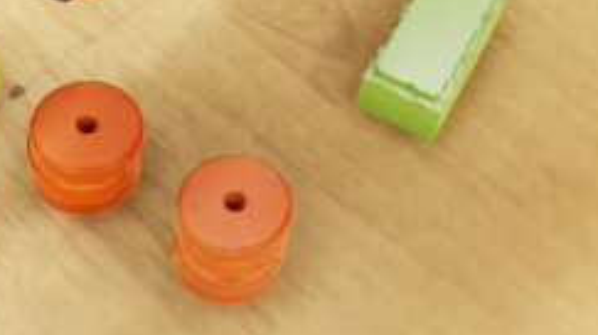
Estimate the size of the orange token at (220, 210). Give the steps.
Physical size ≈ 3.7 cm
Endpoints: (175, 210), (292, 210)
Size in pixels = 292 - 175 = 117 px
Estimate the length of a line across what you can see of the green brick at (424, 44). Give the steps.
Physical size ≈ 3.5 cm
Endpoints: (393, 27), (472, 70)
Size in pixels = √((472 - 393)² + (70 - 27)²) = 90 px
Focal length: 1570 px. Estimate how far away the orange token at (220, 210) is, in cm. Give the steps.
Depth = focal length × physical size / size in pixels = 1570 × 3.7 / 117 = 49.6 cm
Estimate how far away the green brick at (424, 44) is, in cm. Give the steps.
Depth = focal length × physical size / size in pixels = 1570 × 3.5 / 90 = 61.1 cm
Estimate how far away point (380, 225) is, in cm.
55.6
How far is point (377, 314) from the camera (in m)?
0.54
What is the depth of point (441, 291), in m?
0.55
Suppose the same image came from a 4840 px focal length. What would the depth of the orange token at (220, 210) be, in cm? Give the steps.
Depth = focal length × physical size / size in pixels = 4840 × 3.7 / 117 = 153.1 cm
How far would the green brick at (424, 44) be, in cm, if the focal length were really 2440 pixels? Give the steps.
Depth = focal length × physical size / size in pixels = 2440 × 3.5 / 90 = 94.9 cm
